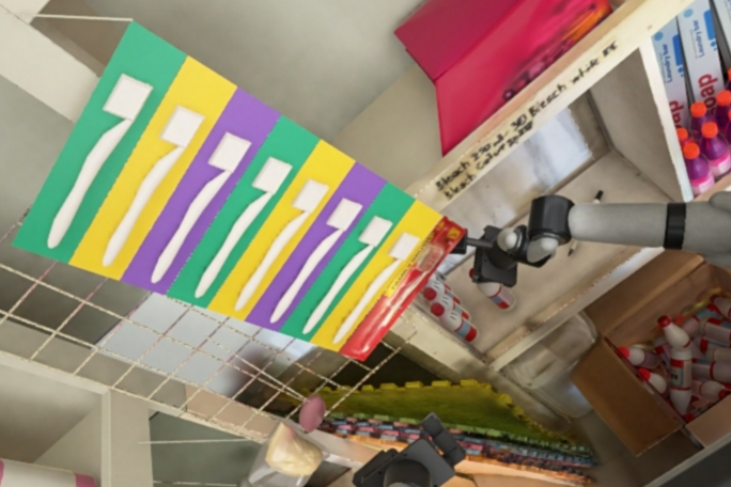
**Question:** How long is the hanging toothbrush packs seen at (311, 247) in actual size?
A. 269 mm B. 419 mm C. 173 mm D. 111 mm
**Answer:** B

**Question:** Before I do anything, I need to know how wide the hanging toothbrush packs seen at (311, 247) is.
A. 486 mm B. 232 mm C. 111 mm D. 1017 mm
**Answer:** B

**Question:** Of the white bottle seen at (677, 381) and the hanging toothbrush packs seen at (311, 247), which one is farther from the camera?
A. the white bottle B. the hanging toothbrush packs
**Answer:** A

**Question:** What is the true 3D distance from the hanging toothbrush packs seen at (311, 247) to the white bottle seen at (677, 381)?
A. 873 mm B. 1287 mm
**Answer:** A

